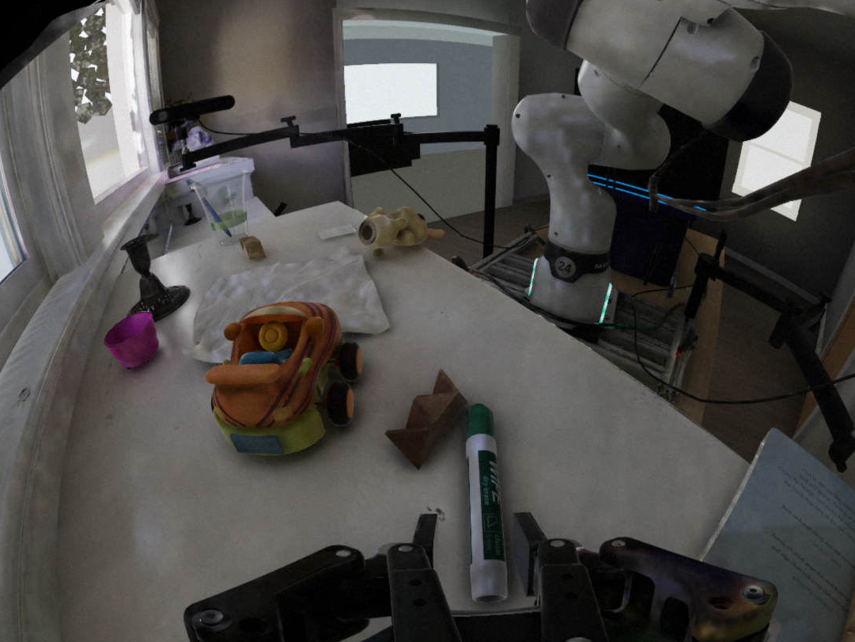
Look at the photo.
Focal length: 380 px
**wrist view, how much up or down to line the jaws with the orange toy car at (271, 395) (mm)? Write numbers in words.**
up: fifty-eight millimetres

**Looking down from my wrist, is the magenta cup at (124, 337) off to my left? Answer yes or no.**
yes

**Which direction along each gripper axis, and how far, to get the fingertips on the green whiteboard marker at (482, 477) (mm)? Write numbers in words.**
right: six millimetres, up: sixteen millimetres, forward: thirty-nine millimetres

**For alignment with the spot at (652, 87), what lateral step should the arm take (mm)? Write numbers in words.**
right: one hundred thirty-seven millimetres

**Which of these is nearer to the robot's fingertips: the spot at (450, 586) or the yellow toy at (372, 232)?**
the spot at (450, 586)

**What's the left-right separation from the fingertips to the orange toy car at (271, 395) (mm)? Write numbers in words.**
left: one hundred seven millimetres

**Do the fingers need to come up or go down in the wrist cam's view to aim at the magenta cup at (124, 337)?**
up

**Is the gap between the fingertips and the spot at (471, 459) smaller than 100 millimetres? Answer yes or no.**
yes

